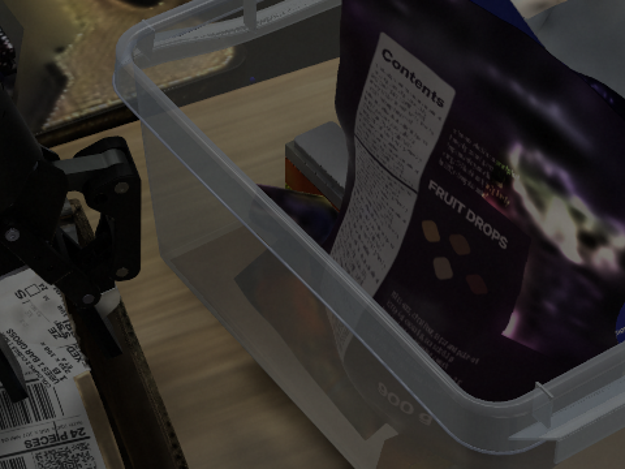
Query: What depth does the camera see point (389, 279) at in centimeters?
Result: Approximately 101.2 centimetres.
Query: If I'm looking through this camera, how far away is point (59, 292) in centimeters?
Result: I'd estimate 102.0 centimetres.
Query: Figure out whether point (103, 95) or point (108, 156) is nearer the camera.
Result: Pretty sure it's point (108, 156).
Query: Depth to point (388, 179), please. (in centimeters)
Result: Close to 99.3 centimetres.
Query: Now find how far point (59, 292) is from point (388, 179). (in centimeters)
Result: Best guess: 16.3 centimetres.
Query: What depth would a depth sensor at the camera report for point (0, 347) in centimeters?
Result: Point (0, 347) sits about 94.0 centimetres away.
